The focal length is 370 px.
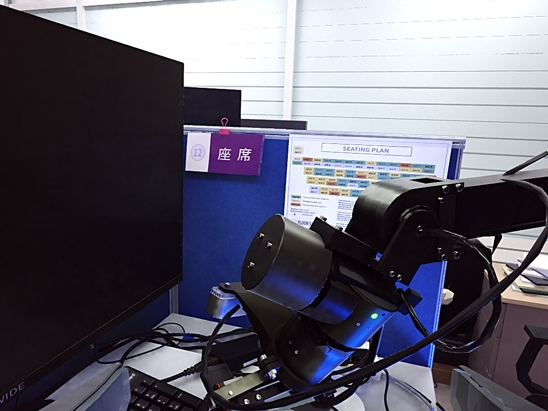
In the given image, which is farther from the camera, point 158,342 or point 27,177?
point 158,342

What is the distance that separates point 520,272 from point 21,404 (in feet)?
2.083

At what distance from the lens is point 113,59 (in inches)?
16.72

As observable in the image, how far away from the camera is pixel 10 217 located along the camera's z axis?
0.332 m

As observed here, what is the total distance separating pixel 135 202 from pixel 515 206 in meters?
0.429

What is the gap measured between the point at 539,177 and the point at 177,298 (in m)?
0.795

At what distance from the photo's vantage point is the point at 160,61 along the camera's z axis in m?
0.506

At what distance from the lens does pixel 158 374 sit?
23.86 inches

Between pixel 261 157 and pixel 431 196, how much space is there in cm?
52.4

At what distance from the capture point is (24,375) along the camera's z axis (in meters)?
0.366

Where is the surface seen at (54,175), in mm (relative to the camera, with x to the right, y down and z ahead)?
(-221, -30, 369)

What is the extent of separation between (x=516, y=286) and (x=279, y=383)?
150.8 centimetres

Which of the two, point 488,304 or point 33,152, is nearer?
point 33,152

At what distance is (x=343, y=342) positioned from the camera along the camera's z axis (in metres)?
0.274

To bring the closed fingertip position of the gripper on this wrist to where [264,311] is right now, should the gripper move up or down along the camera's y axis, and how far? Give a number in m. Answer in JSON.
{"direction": "down", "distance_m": 0.049}

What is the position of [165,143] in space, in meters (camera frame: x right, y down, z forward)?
(-0.160, -0.092, 0.540)

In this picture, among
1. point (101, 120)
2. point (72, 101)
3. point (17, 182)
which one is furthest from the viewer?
point (101, 120)

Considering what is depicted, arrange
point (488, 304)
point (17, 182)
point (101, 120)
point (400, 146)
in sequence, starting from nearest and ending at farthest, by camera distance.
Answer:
point (17, 182)
point (101, 120)
point (400, 146)
point (488, 304)

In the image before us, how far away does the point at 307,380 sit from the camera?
0.294 m

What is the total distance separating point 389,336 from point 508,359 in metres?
0.990

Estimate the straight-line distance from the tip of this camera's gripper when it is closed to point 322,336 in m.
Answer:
0.200

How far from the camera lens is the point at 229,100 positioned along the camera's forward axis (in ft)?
3.989

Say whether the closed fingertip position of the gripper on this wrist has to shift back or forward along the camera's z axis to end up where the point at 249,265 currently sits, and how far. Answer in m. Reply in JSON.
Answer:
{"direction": "forward", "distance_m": 0.162}

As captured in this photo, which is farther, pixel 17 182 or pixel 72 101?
pixel 72 101

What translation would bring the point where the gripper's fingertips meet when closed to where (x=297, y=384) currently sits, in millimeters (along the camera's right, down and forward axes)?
(15, 93, 190)

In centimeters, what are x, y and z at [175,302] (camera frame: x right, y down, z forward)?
(-24.3, 23.9, 90.5)

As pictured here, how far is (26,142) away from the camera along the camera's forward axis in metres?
0.337
